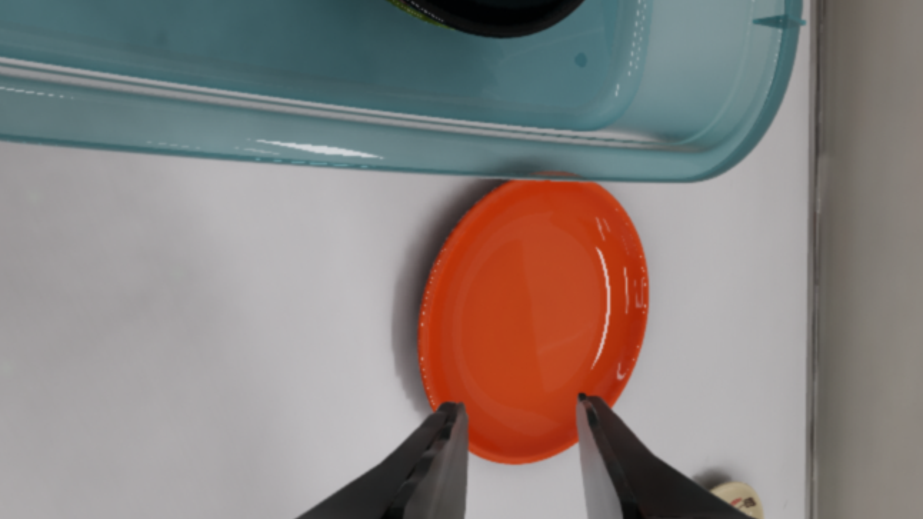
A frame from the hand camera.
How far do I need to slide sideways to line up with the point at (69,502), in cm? left 15.8 centimetres
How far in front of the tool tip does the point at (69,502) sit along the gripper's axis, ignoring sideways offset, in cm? approximately 1.3 centimetres
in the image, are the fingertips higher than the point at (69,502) yes
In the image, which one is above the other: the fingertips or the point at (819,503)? the fingertips
